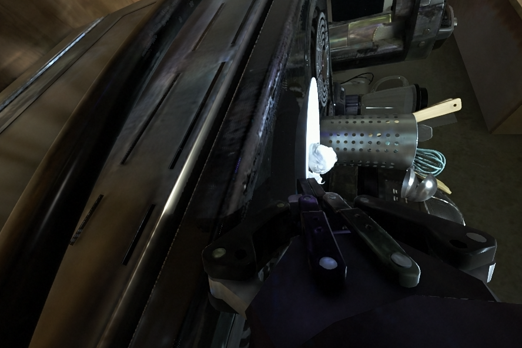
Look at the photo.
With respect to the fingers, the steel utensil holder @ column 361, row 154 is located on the right.
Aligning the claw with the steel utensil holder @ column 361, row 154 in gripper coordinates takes 165 mm to the right and 26 mm down.
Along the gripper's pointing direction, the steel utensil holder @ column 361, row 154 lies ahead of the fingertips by 218 mm.
